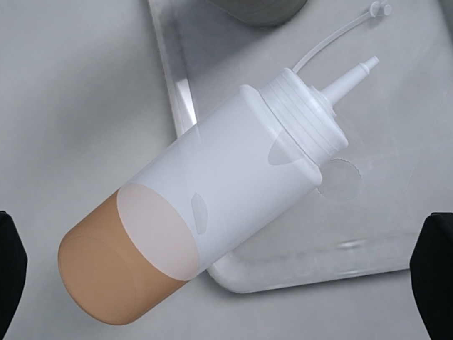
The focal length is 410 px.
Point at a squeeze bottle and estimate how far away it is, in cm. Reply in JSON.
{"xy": [209, 212], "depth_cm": 20.4}
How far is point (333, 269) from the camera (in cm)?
23.4
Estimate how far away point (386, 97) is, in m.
0.233
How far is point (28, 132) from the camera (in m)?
0.367
